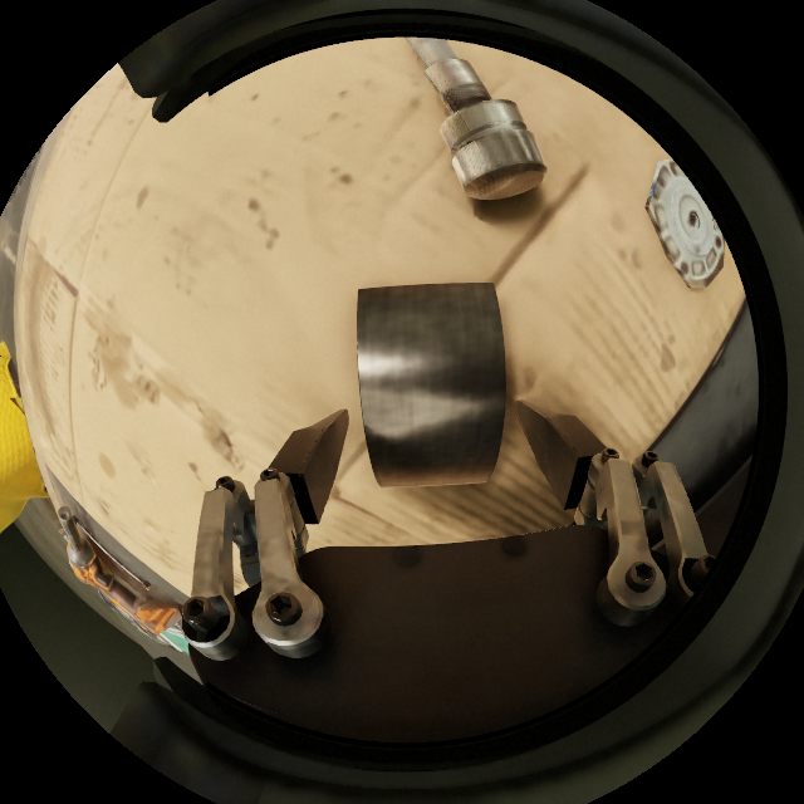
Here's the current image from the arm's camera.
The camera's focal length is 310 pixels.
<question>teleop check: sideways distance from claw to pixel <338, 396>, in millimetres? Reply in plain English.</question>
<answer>Probably 48 mm to the left.</answer>
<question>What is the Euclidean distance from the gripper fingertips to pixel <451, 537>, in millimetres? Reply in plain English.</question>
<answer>roughly 109 mm</answer>
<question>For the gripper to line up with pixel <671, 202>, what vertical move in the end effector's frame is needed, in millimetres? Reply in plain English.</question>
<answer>Move 124 mm up.</answer>
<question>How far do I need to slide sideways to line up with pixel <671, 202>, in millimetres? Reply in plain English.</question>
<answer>It comes to 140 mm to the right.</answer>
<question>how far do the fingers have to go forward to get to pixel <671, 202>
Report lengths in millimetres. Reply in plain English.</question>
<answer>I'd say 10 mm.</answer>
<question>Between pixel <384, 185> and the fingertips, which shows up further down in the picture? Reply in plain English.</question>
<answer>In the picture, the fingertips appear further down.</answer>
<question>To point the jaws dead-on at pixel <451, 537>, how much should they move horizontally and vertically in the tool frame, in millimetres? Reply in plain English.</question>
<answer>It's 20 mm to the right and 106 mm down in the gripper's frame.</answer>
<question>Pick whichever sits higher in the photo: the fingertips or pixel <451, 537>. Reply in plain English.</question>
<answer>In the photo, the fingertips appear higher than pixel <451, 537>.</answer>
